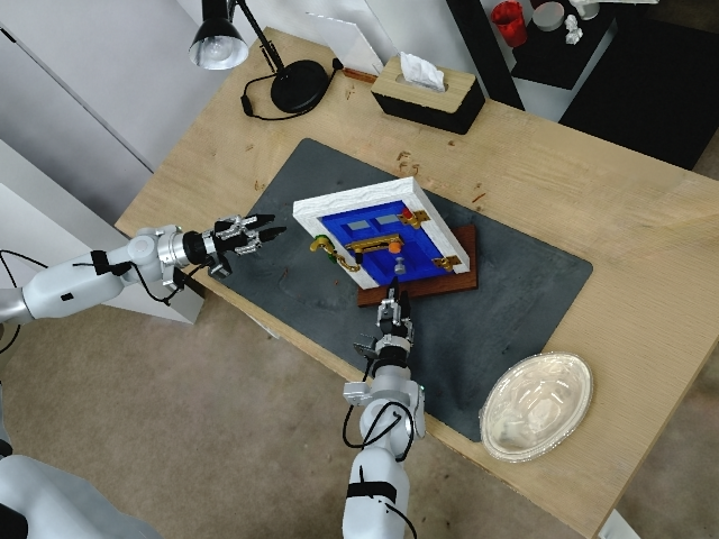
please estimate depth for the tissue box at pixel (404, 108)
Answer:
It's 200cm away.
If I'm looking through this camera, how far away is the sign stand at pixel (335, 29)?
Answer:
200cm.
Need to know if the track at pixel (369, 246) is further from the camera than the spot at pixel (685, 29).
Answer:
no
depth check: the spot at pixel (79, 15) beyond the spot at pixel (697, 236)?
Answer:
yes
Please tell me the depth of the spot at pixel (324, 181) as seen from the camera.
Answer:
207cm or so.
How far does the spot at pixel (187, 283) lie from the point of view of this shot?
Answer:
312cm or so.
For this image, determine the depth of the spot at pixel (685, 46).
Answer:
It's 262cm away.
